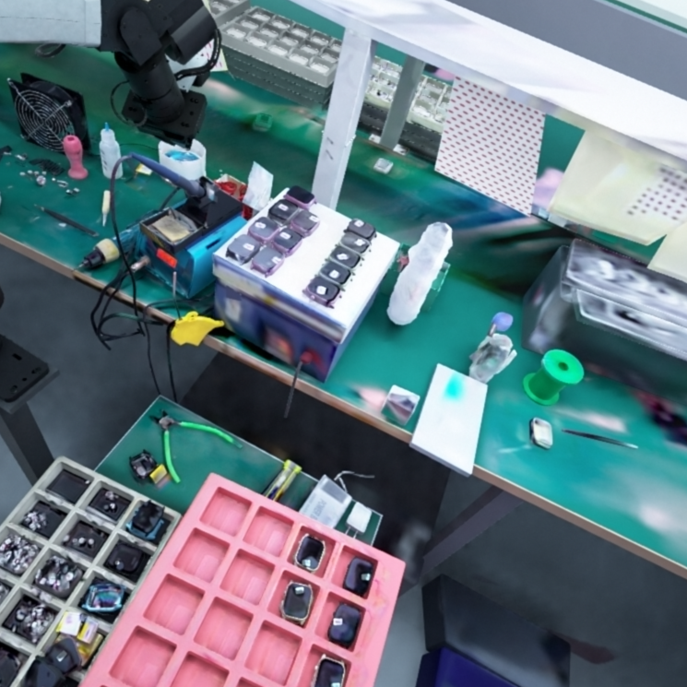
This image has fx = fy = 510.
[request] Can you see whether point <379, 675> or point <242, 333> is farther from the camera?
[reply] Point <379, 675>.
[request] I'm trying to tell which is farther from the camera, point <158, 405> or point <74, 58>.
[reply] Point <74, 58>.
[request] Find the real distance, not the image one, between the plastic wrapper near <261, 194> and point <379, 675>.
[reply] 114.7 centimetres.
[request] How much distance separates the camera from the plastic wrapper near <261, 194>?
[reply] 92.5 centimetres.
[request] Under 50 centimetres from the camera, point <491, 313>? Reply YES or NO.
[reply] NO.
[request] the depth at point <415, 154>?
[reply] 131.3 centimetres.
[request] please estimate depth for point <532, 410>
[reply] 88.9 centimetres.
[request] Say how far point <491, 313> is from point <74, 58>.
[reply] 114.2 centimetres.
